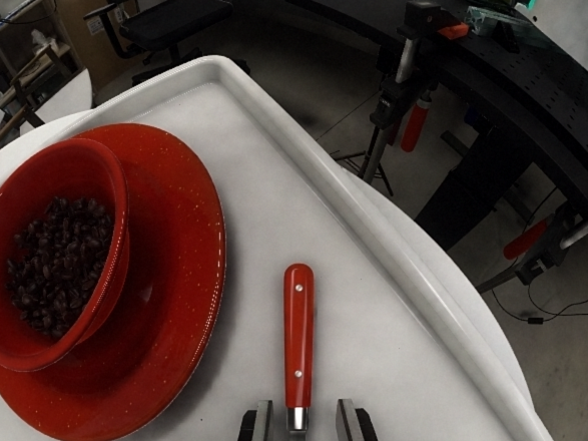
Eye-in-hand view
(1) From the gripper's perspective, how far above or below its aim is point (x=580, y=97)?
Solution: up by 0.233m
(2) How much further along its pointing direction must the tool tip go to reach the level of point (x=121, y=368)?
Solution: 0.014m
(3) Do I correct left or right to get aligned with point (x=251, y=301)?
Solution: left
(4) Right or left: which way to slide the gripper toward point (x=121, y=368)?
Solution: left
(5) Which way must you shift to be aligned with point (x=580, y=97): left or right?
Solution: right
(6) vertical gripper-frame offset to point (x=121, y=368)?
Solution: up by 0.007m
(7) In the camera on the hand, point (x=251, y=301) is how much up or down from the gripper center line?
Solution: up by 0.047m
